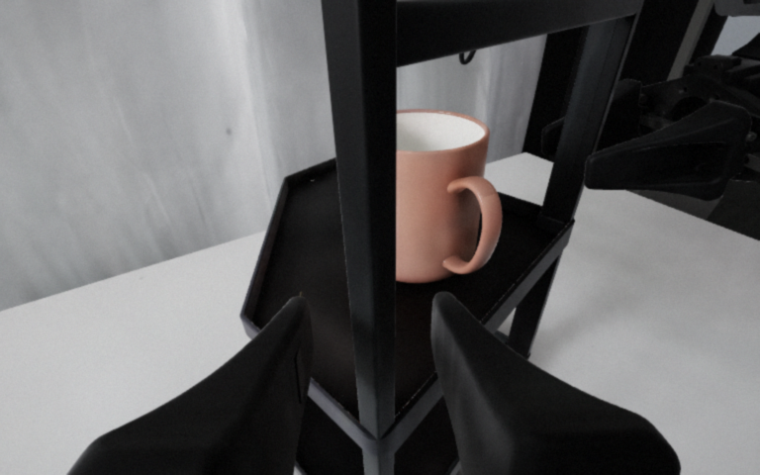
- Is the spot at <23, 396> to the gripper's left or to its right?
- Left
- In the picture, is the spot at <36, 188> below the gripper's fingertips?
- No
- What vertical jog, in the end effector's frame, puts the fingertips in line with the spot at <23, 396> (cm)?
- 21.3 cm down
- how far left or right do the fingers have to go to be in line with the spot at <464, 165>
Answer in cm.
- 4.9 cm right
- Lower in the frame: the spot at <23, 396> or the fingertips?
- The spot at <23, 396>
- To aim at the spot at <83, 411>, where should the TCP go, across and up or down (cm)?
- 27.5 cm left, 21.5 cm down
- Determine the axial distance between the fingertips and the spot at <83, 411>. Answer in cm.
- Roughly 15.7 cm
